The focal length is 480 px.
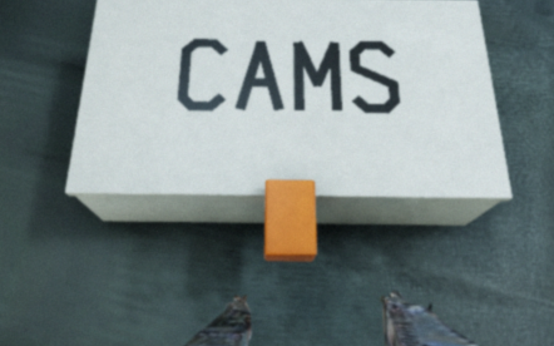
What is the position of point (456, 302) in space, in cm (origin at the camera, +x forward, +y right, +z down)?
(20.4, 7.7, 5.6)

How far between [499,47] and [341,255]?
0.466 ft

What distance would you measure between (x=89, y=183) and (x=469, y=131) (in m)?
0.147

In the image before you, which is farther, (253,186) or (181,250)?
(181,250)

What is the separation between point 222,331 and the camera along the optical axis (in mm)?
117

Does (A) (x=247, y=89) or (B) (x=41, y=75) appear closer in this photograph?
(A) (x=247, y=89)

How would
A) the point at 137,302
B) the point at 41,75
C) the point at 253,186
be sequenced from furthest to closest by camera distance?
1. the point at 41,75
2. the point at 137,302
3. the point at 253,186

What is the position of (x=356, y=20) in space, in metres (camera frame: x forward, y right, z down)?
(0.206, 0.034, -0.065)

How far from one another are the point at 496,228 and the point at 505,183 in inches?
1.75

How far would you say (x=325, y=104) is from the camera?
7.51 inches

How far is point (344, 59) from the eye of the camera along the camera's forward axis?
199mm

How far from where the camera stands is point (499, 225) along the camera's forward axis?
217 millimetres

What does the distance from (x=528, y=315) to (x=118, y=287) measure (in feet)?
0.576

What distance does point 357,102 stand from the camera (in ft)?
0.628

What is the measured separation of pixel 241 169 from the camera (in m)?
0.179

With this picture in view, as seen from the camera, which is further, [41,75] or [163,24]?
[41,75]

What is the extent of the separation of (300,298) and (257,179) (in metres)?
0.059

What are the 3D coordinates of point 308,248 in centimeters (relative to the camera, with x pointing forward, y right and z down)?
(16.1, 1.1, 2.6)

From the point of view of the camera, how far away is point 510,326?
7.89 inches

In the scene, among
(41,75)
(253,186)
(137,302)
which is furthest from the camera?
(41,75)

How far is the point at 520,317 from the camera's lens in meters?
0.202

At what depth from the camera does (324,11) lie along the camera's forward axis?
0.208 m

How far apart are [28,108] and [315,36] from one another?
0.144 metres
